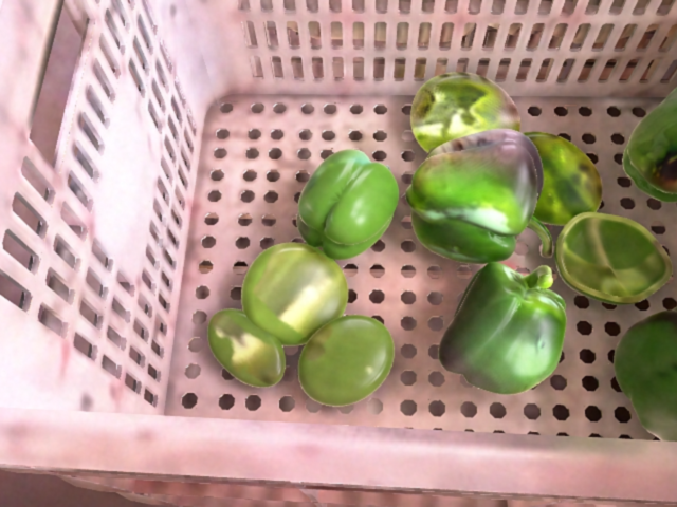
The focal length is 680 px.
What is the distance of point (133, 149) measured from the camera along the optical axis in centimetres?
39.9

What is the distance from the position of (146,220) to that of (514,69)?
1.002ft

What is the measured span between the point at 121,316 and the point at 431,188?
0.219 m

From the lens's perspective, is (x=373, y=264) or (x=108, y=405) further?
(x=373, y=264)

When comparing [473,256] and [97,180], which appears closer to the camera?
[97,180]

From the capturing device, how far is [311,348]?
1.505 feet

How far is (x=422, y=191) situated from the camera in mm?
472

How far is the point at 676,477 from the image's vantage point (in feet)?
0.597

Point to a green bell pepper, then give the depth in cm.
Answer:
(344,212), 45.7 cm

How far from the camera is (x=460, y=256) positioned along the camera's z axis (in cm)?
47.8

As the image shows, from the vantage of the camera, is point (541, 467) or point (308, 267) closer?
point (541, 467)

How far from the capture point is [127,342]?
39.5cm

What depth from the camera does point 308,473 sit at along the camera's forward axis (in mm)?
184

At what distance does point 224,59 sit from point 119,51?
172mm

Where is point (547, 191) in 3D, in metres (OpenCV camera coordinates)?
(0.153, -0.045, 0.500)

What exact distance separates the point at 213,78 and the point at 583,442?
0.445m

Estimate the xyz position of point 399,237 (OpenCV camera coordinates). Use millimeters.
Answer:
(46, -12, 518)

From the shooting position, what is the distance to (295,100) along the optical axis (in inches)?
22.49
